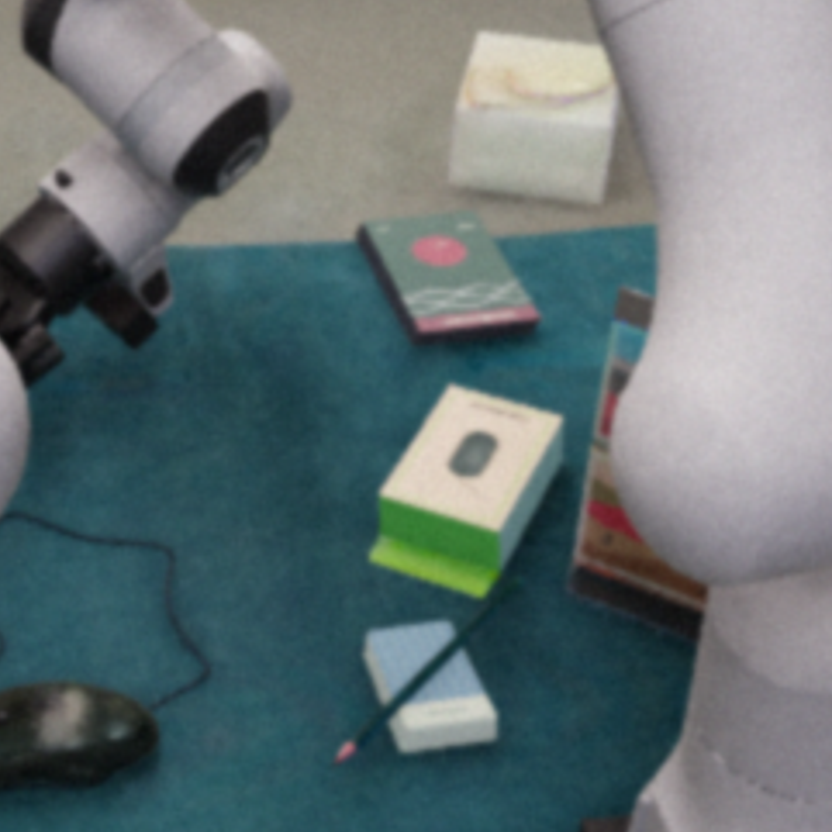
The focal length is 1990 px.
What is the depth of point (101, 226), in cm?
133.5
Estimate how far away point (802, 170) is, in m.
0.832
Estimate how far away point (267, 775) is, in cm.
113.2
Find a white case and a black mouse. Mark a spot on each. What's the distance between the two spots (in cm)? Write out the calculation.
White case: pixel (547, 139), depth ≈ 302.3 cm
Black mouse: pixel (53, 719), depth ≈ 111.8 cm
Offset in the image plane ≈ 65.4 cm
Depth offset = 302.3 − 111.8 = 190.5 cm
Straight-line distance = √(offset in the image plane² + depth offset²) = √(65.4² + 190.5²) = 201.4 cm
